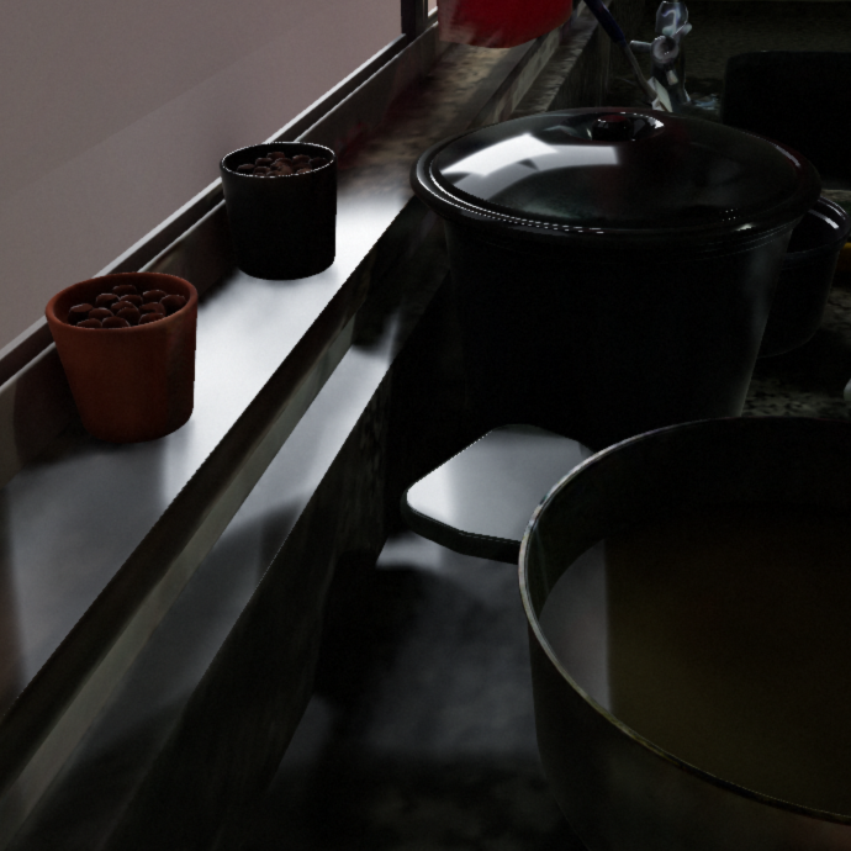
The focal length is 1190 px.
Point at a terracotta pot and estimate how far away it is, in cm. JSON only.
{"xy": [136, 326], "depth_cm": 35.8}
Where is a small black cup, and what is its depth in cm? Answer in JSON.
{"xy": [267, 210], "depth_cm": 48.0}
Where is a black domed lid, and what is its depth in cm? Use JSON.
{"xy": [554, 189], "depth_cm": 50.2}
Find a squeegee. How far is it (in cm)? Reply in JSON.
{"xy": [657, 89], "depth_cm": 114.8}
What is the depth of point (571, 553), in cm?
44.0
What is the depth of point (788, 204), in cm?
50.1
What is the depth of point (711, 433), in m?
0.461
